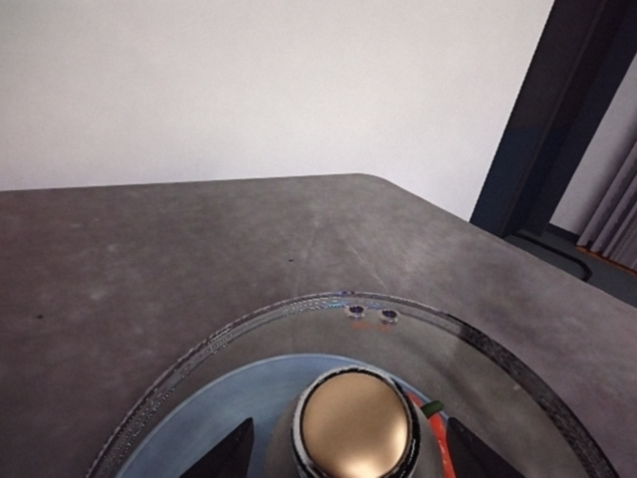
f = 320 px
How much distance separates the camera from the surface at (511,331)?
(A) 156 cm (B) 54 cm (C) 92 cm (D) 32 cm
D
farther from camera: the surface at (633,451) than the surface at (72,277)?
(A) No (B) Yes
A
The surface at (51,14) or the surface at (471,135): which one is nearer the camera?
(A) the surface at (471,135) (B) the surface at (51,14)
B
